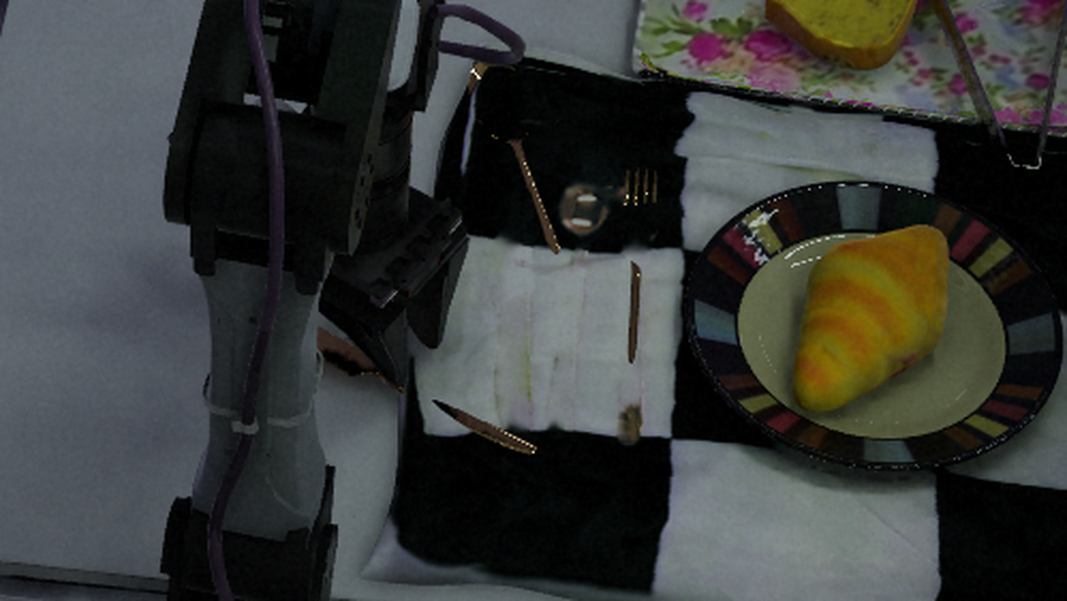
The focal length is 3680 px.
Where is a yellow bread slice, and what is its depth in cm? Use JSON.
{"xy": [837, 1], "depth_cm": 236.0}
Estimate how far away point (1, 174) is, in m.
2.277
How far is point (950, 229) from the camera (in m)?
2.245
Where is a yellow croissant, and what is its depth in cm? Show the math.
Location: (894, 274)
Edges: (802, 314), (944, 323)
Size in pixels = sqrt((944 - 802)^2 + (323 - 314)^2) = 142 px
Physical size ≈ 8.4 cm
Depth = focal length * physical size / size in pixels = 3680 * 8.4 / 142 = 217.7 cm
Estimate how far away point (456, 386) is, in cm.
216.9
